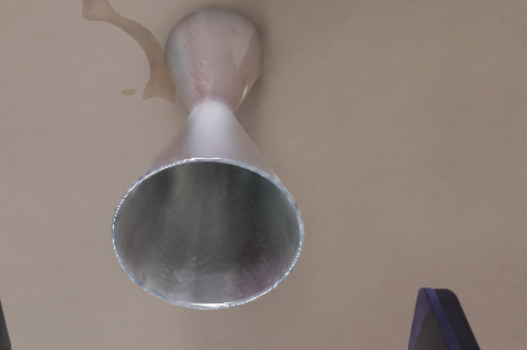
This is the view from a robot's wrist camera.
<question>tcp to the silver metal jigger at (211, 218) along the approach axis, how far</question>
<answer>40 mm.</answer>
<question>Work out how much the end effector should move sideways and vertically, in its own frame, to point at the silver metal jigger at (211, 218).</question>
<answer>Left 1 mm / down 15 mm.</answer>
